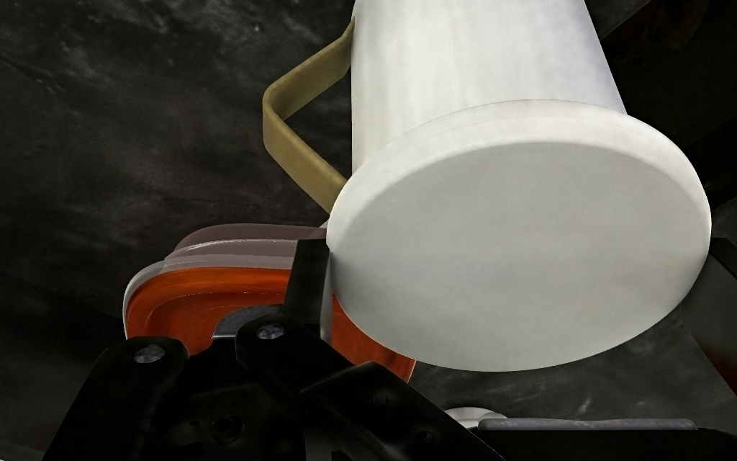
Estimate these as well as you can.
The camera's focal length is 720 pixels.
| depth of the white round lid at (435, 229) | 14 centimetres |
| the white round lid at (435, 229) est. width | 8 centimetres |
